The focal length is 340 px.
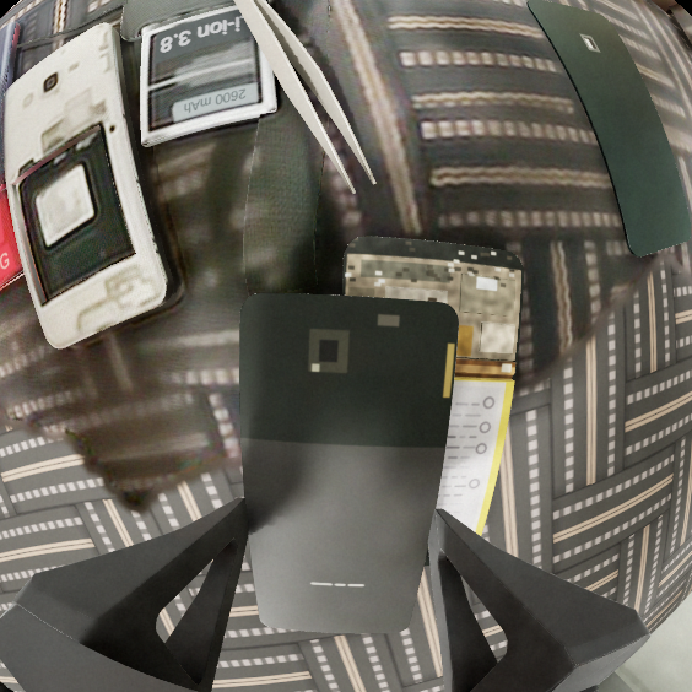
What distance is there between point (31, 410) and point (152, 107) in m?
0.16

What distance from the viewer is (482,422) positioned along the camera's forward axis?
0.12 m

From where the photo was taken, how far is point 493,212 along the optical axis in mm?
116

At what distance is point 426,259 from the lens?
115 mm

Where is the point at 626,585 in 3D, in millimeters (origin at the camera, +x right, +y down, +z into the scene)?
(188, 156, 126)

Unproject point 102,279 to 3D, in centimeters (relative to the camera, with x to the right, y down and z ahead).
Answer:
(-9.6, -2.8, 10.8)

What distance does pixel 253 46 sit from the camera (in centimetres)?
9.1

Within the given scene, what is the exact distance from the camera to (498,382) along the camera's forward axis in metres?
0.12

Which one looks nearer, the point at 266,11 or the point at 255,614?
the point at 266,11

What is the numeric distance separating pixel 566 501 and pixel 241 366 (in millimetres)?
165

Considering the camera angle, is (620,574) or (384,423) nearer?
(384,423)

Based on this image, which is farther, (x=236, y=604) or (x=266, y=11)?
(x=236, y=604)

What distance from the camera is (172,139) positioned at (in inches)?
4.14

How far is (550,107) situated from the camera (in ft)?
0.34

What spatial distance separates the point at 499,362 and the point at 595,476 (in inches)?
3.76

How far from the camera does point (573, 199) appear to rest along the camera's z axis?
0.11 metres

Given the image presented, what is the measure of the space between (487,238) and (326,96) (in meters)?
0.08
